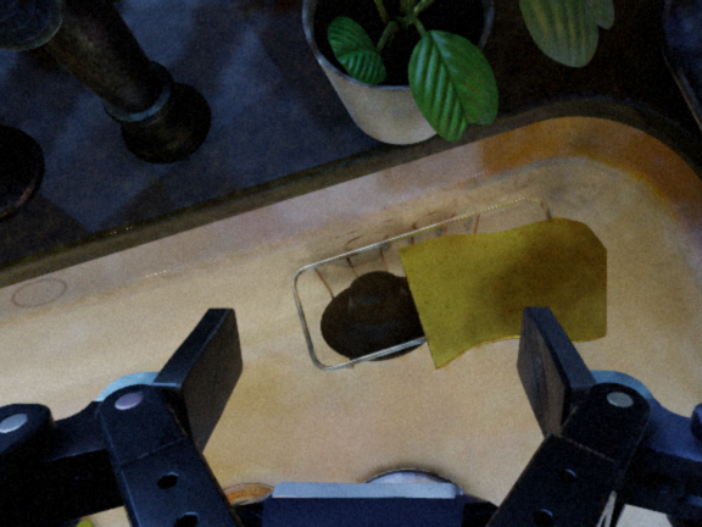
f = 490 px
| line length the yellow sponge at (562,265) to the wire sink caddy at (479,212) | 6 centimeters |
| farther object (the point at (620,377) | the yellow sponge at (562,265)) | the yellow sponge at (562,265) |
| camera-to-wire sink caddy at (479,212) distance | 31 centimeters |
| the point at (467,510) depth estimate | 8 centimeters |
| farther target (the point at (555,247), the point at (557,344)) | the point at (555,247) |
